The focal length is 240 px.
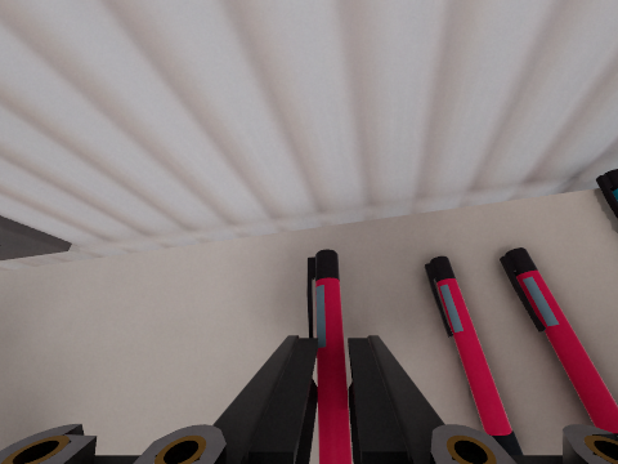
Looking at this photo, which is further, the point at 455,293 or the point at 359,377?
the point at 455,293

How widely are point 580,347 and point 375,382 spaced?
0.113m

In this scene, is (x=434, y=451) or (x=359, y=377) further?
(x=359, y=377)

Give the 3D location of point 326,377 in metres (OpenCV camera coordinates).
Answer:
(0.008, 0.052, 0.086)

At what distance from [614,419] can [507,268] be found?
69mm

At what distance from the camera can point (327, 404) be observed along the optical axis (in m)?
0.082

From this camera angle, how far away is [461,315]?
0.115 metres

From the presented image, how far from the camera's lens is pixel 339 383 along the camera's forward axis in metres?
0.085

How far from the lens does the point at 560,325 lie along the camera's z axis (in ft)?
0.328

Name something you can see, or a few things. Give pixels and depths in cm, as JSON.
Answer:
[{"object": "pink writing instrument barrel", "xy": [330, 333], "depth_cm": 9.3}]

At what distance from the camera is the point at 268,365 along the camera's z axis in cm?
7.1

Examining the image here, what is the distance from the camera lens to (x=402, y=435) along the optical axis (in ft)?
0.137

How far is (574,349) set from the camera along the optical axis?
0.094 meters

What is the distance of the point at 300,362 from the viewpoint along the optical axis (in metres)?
0.073

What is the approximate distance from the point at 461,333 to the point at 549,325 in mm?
41

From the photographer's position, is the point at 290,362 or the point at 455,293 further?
the point at 455,293

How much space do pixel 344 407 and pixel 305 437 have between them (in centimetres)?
2.2

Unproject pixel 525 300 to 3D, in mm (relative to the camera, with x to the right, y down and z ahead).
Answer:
(114, 36, 111)
